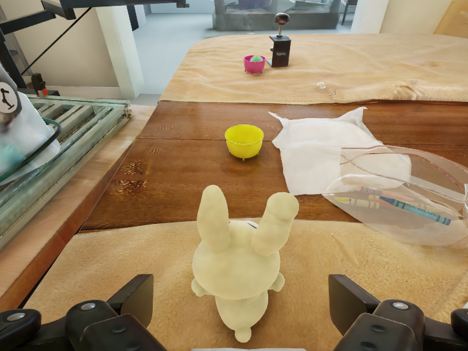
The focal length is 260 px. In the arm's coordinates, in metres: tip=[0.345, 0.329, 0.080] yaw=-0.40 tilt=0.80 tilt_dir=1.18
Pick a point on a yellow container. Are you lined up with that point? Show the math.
Yellow container: pixel (236, 139)
Going straight down, the gripper lands at: (239, 350)
Error right in the image ≈ 0.003 m
Error up in the image ≈ 0.298 m
Image right, in the arm's axes = (cos(yaw), sin(yaw)) = (cos(-0.40), sin(-0.40)) = (0.921, -0.389)
Image up, in the arm's axes = (-sin(yaw), cos(yaw)) = (0.389, 0.921)
Move = error right × image right + error up × image up = 0.003 × (0.921, -0.389) + 0.298 × (0.389, 0.921) = (0.119, 0.273) m
New position = tip + move = (0.345, 0.329) + (0.119, 0.273) = (0.464, 0.602) m
Length of the move = √(0.119² + 0.273²) = 0.298 m
Lined up (within 0.02 m)? 0.298 ≥ 0.02, so no
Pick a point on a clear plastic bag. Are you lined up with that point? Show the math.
Clear plastic bag: pixel (434, 205)
Going straight down, the gripper lands at: (239, 350)
Error right in the image ≈ 0.185 m
Error up in the image ≈ 0.098 m
Image right, in the arm's axes = (cos(yaw), sin(yaw)) = (cos(-0.40), sin(-0.40)) = (0.921, -0.389)
Image up, in the arm's axes = (-sin(yaw), cos(yaw)) = (0.389, 0.921)
Move = error right × image right + error up × image up = 0.185 × (0.921, -0.389) + 0.098 × (0.389, 0.921) = (0.209, 0.018) m
New position = tip + move = (0.345, 0.329) + (0.209, 0.018) = (0.554, 0.347) m
Length of the move = √(0.209² + 0.018²) = 0.210 m
Lined up (within 0.02 m)? 0.210 ≥ 0.02, so no
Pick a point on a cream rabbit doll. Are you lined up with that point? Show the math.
Cream rabbit doll: pixel (233, 250)
Going straight down, the gripper lands at: (239, 350)
Error right in the image ≈ -0.004 m
Error up in the image ≈ 0.027 m
Image right, in the arm's axes = (cos(yaw), sin(yaw)) = (cos(-0.40), sin(-0.40)) = (0.921, -0.389)
Image up, in the arm's axes = (-sin(yaw), cos(yaw)) = (0.389, 0.921)
Move = error right × image right + error up × image up = -0.004 × (0.921, -0.389) + 0.027 × (0.389, 0.921) = (0.007, 0.026) m
New position = tip + move = (0.345, 0.329) + (0.007, 0.026) = (0.352, 0.355) m
Length of the move = √(0.007² + 0.026²) = 0.027 m
Lined up (within 0.02 m)? 0.027 ≥ 0.02, so no
